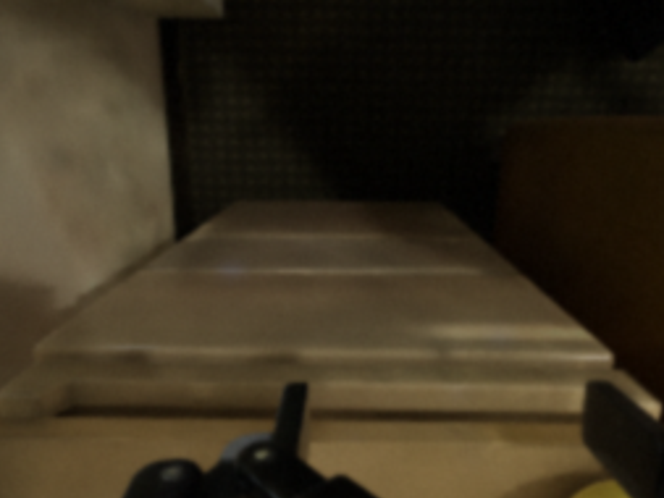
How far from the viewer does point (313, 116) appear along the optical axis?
92.1cm

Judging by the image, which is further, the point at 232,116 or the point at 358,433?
the point at 232,116

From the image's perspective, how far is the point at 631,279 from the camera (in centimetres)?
42.4

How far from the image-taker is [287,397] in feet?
0.453

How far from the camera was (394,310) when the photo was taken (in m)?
0.373

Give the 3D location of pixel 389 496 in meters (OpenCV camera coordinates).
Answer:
(0.032, 0.136, 0.256)

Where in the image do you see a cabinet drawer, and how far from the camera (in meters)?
(421, 336), 0.327 meters

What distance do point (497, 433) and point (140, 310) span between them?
0.890 feet

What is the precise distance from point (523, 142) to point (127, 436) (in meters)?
0.645

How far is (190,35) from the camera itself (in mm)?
891

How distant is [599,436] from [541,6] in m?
0.925

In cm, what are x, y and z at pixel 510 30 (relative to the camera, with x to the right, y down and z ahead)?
(32.8, -40.1, 87.0)

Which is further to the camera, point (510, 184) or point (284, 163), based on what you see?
point (284, 163)

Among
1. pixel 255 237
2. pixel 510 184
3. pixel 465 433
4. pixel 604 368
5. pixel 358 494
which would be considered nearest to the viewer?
pixel 358 494

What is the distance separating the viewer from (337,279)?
0.447 m

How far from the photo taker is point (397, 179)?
946 millimetres

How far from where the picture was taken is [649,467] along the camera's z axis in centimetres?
11.3

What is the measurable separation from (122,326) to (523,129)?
2.011 feet
